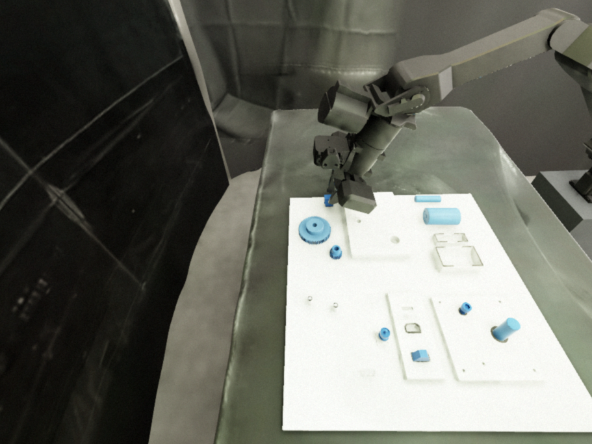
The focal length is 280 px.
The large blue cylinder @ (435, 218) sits 53.2 centimeters from the camera.
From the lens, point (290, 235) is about 55.6 centimeters away.
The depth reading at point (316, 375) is 41.4 centimeters.
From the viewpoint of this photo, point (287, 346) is 43.7 centimeters away.
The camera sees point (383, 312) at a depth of 46.0 centimeters.
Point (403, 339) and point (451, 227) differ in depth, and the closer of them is point (403, 339).
